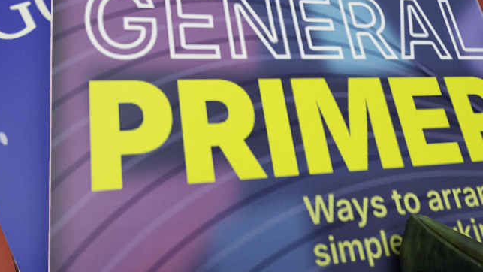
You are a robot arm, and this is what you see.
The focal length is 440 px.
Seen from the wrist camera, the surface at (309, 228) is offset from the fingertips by 0.028 m to the right.
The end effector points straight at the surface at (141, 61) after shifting 0.012 m to the left and 0.035 m up.
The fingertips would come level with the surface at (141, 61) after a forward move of 0.030 m.
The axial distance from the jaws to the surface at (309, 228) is 0.005 m.
